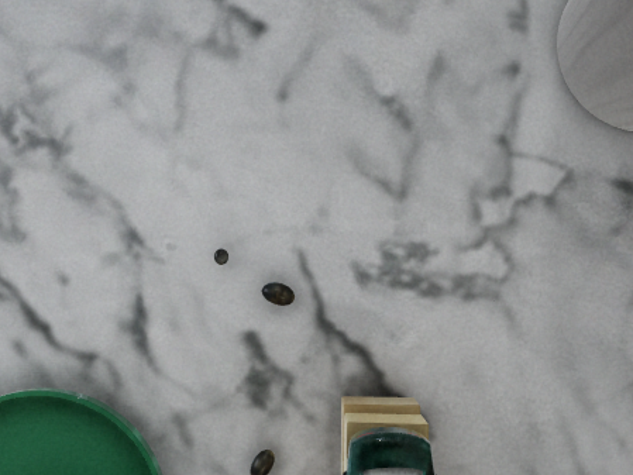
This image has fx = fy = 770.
> Check whether the distance from the camera to the surface at 501,0 is below 60 cm. Return JSON.
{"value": true}
> What's the camera depth reading for the surface at 456,392? Report lengths in centimeters. A rough figure will do. Return JSON.
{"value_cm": 26}
> How far is the surface at 207,386 located from the surface at 2,413? Report lengths in centimeters. A rough figure will do. Return JSON.
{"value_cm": 7}
